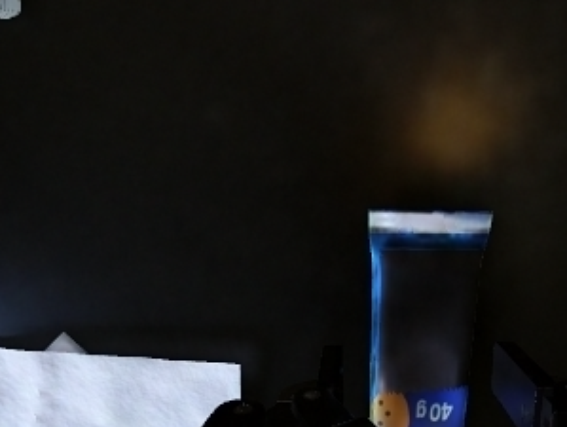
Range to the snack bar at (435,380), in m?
The depth is 0.152 meters.
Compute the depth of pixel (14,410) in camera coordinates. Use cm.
19.3 centimeters or so.
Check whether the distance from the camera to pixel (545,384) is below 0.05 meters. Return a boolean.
false
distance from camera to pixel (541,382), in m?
The camera is 0.106 meters from pixel (541,382).
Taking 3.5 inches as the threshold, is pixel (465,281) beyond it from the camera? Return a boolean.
true
